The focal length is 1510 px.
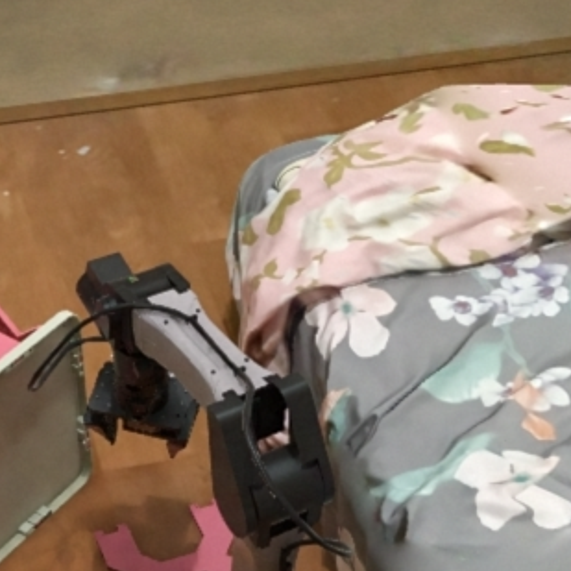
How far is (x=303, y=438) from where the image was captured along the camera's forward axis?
4.278ft

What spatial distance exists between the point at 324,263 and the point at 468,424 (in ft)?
0.892

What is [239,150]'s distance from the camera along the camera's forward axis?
2480 millimetres

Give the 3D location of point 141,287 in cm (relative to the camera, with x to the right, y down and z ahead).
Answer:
(-13.8, 0.2, 144.7)

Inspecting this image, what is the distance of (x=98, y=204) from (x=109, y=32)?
0.549m

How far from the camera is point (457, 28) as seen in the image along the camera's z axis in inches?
111.01

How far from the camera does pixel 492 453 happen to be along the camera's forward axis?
156.2 centimetres

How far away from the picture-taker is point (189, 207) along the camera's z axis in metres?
2.347

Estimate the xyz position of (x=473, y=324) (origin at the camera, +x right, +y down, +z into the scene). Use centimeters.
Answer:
(21.5, 4.5, 172.4)

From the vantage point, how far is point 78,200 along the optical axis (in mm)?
2357

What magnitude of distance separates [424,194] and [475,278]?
0.385ft

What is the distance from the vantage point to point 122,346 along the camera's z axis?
4.850 ft

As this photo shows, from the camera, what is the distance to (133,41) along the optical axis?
2757mm
